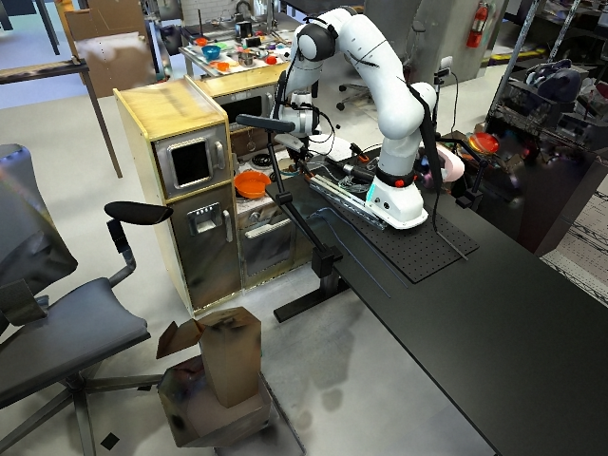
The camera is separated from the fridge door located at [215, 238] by 1.70 m.
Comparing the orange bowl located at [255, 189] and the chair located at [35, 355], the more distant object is the orange bowl.
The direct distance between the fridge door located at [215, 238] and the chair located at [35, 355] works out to 0.74 m.
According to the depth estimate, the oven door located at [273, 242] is 1.93 m from the camera.
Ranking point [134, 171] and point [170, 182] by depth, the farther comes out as point [134, 171].
